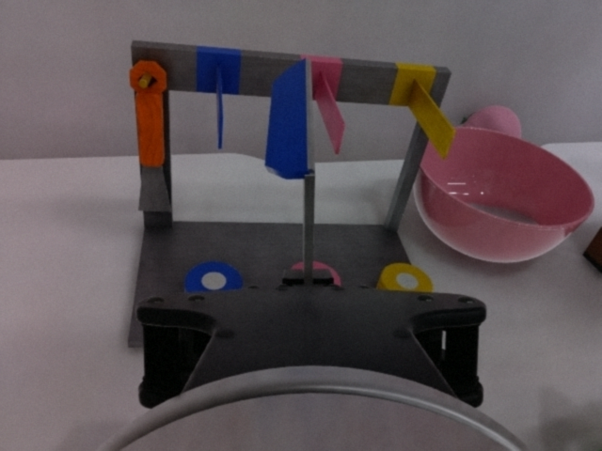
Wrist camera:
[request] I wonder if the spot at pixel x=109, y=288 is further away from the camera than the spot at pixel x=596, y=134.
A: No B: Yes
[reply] A
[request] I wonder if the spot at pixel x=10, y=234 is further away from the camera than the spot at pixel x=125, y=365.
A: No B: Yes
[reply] B
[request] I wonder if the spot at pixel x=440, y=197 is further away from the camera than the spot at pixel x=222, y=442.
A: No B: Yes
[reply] B
